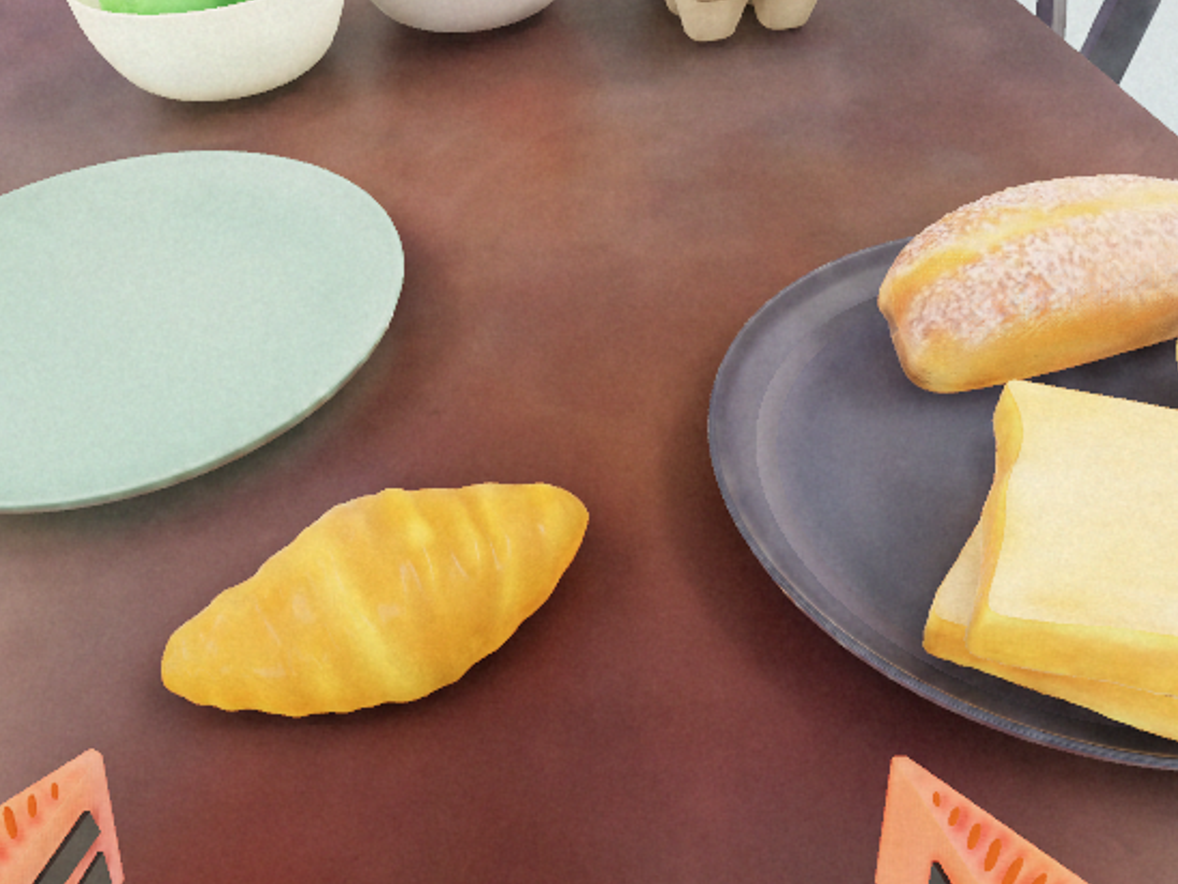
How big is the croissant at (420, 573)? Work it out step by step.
Physical size ~ 12.1 cm
Edges: (244, 709), (538, 484)
Size in the image = sqrt((538 - 244)**2 + (709 - 484)**2) = 370 px
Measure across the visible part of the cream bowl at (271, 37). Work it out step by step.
Physical size ~ 14.6 cm
Edges: (79, 22), (334, 33)
Size in the image = sqrt((334 - 79)**2 + (33 - 22)**2) = 255 px
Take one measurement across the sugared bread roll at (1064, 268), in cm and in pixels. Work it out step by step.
Physical size ~ 7.2 cm
Edges: (1042, 181), (1089, 361)
Size in the image = sqrt((1089 - 1042)**2 + (361 - 181)**2) = 186 px
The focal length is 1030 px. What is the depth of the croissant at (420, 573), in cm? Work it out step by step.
Depth = focal length * physical size / size in the image = 1030 * 12.1 / 370 = 33.7 cm
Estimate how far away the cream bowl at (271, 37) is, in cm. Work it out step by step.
Depth = focal length * physical size / size in the image = 1030 * 14.6 / 255 = 59.0 cm
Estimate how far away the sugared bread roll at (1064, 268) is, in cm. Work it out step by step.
Depth = focal length * physical size / size in the image = 1030 * 7.2 / 186 = 39.9 cm
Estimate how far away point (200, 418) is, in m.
0.432
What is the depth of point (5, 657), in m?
0.362
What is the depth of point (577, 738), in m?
0.323
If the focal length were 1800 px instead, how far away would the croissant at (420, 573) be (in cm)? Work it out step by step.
Depth = focal length * physical size / size in the image = 1800 * 12.1 / 370 = 58.9 cm
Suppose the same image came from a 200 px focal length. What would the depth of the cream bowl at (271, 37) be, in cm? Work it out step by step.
Depth = focal length * physical size / size in the image = 200 * 14.6 / 255 = 11.5 cm
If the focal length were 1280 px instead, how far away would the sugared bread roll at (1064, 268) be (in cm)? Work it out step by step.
Depth = focal length * physical size / size in the image = 1280 * 7.2 / 186 = 49.5 cm
